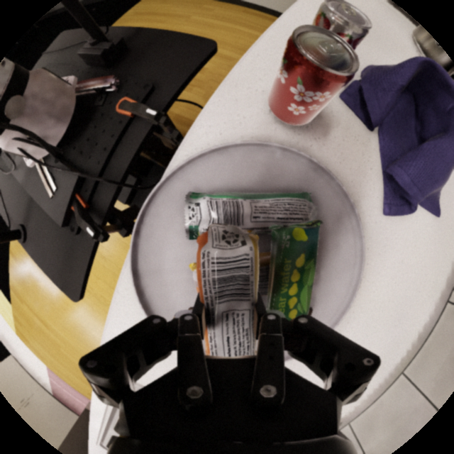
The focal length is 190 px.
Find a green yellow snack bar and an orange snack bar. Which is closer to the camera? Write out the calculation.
Green yellow snack bar: at (293, 262), depth: about 15.3 cm
Orange snack bar: at (225, 242), depth: about 12.4 cm
Comparison: 12.4 < 15.3
Answer: orange snack bar
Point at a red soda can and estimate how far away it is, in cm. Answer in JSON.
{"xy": [294, 100], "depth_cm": 13.4}
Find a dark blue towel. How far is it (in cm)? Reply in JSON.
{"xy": [421, 167], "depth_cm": 13.9}
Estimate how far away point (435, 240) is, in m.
0.198
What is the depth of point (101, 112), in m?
0.249
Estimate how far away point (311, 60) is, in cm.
8.3
